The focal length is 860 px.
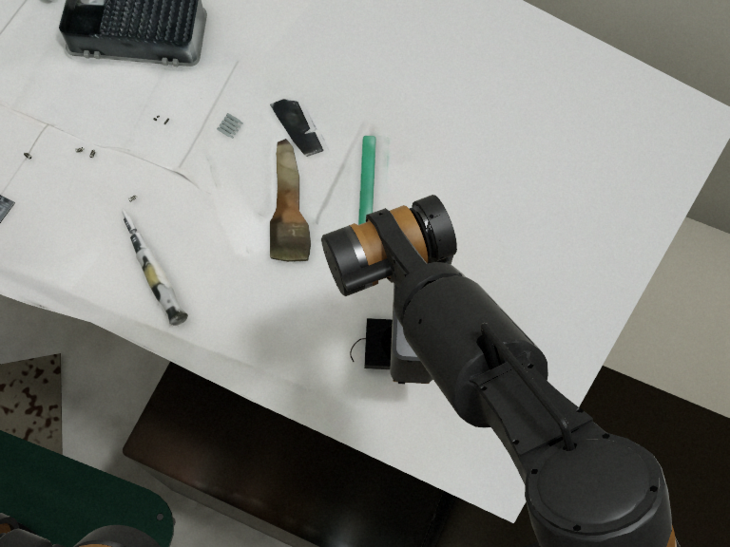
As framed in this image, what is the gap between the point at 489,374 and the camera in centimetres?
49.2

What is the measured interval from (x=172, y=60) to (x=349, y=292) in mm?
586

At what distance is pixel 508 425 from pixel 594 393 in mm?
996

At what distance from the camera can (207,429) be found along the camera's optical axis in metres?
1.34

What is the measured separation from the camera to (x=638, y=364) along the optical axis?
5.953 ft

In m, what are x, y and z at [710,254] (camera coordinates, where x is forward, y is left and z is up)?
(1.911, -0.764, 0.041)

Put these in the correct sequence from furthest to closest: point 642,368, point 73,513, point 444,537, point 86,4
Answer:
point 642,368, point 73,513, point 444,537, point 86,4

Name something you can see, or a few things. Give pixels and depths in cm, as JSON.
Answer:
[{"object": "black plastic clip", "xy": [293, 125], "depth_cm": 108.2}, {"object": "paint brush", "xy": [288, 226], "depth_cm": 102.3}]

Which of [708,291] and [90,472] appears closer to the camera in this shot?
[90,472]

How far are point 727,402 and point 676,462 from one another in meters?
0.50

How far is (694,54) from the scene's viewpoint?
1502 millimetres

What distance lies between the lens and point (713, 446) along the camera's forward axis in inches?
53.93

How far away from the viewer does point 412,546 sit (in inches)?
50.61

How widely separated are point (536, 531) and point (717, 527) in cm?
105.2

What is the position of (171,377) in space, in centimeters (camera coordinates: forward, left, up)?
(137.4, 30.8, -16.6)

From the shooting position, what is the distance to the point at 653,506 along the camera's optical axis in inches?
15.37

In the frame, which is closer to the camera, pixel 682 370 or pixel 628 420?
pixel 628 420

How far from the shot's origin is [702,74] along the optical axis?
1.53m
